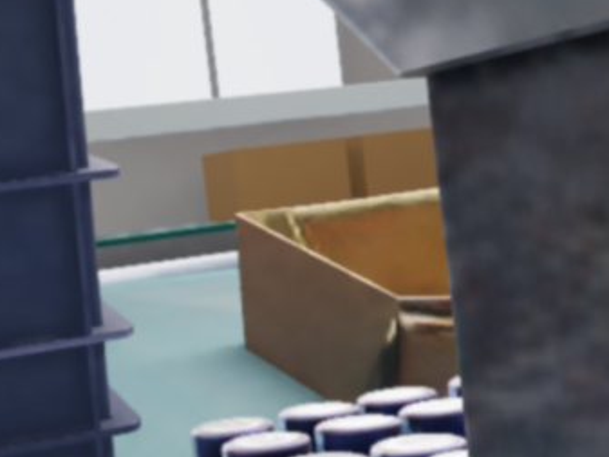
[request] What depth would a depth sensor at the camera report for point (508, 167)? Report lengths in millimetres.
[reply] 200
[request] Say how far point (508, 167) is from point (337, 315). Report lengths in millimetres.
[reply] 504
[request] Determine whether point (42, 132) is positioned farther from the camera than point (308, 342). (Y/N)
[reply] N
